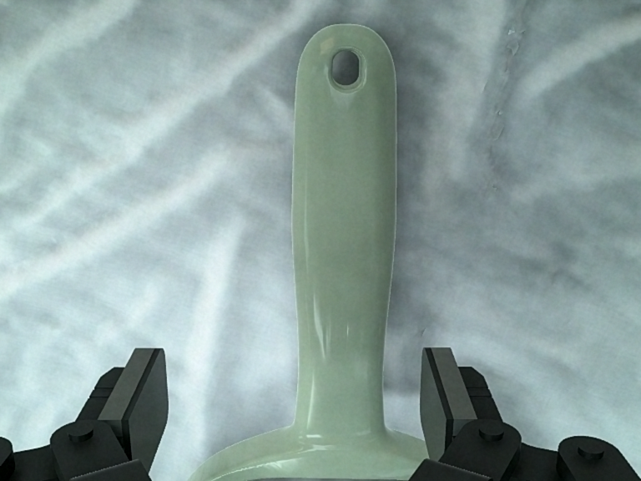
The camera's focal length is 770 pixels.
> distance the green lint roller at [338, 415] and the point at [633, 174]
11.7 centimetres
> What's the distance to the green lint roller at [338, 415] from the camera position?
22.2 centimetres
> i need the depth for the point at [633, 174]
24.0 centimetres
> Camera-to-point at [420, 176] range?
24.6 centimetres
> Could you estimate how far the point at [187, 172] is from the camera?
24.6 centimetres
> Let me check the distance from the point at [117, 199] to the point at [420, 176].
9.7 centimetres
